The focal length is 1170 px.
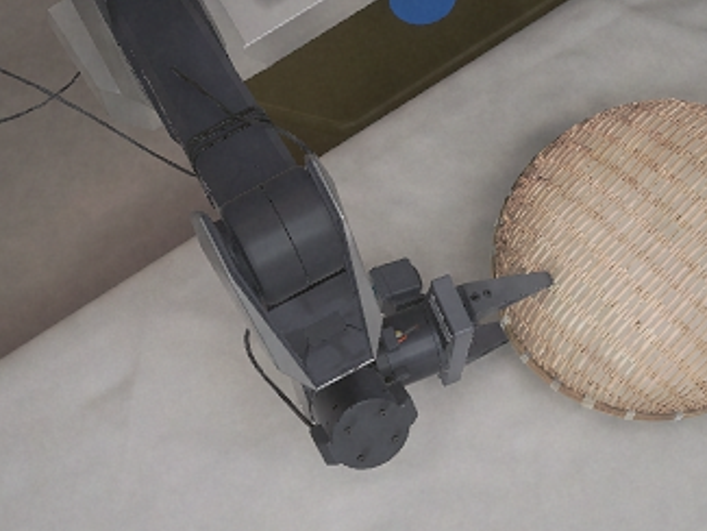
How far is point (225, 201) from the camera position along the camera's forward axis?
0.682 metres

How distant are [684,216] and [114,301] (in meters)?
0.508

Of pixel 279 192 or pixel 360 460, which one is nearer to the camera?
pixel 279 192

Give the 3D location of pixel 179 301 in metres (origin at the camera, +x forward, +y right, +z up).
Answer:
(1.058, -0.155, -0.032)

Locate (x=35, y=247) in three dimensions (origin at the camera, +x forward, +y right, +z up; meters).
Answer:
(1.578, -0.419, 0.024)

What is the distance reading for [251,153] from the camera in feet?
2.291

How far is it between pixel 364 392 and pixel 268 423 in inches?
7.81

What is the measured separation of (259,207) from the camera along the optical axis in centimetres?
65.8

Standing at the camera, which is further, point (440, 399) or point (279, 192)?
point (440, 399)

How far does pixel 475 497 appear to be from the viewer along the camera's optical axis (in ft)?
3.097

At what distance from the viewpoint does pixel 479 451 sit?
37.53 inches

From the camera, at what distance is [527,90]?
3.586ft

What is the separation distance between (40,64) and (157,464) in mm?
886

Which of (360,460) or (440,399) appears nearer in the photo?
(360,460)

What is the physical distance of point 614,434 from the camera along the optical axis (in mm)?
944

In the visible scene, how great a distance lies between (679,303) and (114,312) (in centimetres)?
49.9

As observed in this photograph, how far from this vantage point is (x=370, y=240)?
1054mm
